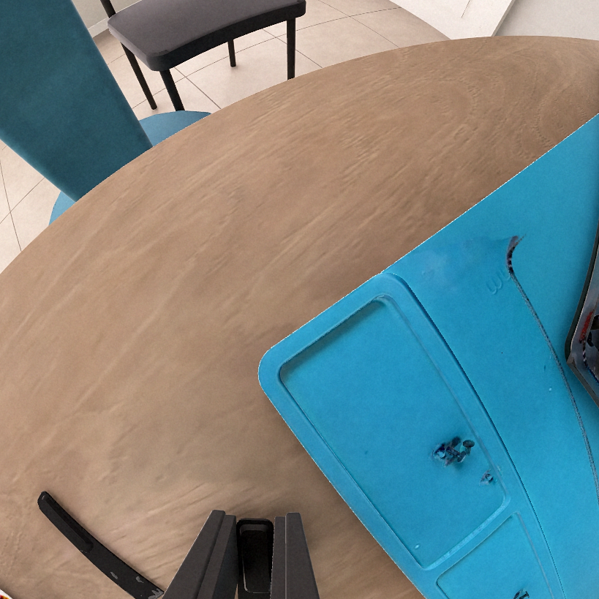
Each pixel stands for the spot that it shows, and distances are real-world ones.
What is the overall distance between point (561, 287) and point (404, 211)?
7.6 centimetres

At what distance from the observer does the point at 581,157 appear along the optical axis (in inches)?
4.69

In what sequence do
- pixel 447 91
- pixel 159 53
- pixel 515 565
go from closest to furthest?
pixel 515 565
pixel 447 91
pixel 159 53

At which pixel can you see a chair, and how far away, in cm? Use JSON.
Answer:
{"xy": [178, 8], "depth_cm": 51.6}

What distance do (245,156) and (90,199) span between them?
0.206ft

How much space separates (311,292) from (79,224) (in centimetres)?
9.2

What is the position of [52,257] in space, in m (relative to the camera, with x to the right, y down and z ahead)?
(-0.095, -0.018, 0.096)

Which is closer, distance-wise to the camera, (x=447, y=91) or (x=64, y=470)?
(x=64, y=470)

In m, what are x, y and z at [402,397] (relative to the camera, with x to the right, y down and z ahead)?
(0.032, 0.029, 0.090)

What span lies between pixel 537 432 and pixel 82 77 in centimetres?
44.1

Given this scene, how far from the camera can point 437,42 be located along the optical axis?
131mm

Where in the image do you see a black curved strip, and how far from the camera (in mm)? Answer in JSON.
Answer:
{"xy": [83, 537], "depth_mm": 73}

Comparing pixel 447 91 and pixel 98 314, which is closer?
pixel 98 314

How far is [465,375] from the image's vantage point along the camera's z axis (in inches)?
3.55

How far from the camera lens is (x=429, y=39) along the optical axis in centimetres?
115.3

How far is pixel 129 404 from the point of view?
0.09m

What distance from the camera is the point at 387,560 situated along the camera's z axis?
0.08 m

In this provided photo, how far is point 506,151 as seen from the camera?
11.5cm

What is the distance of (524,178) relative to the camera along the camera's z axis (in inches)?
4.35
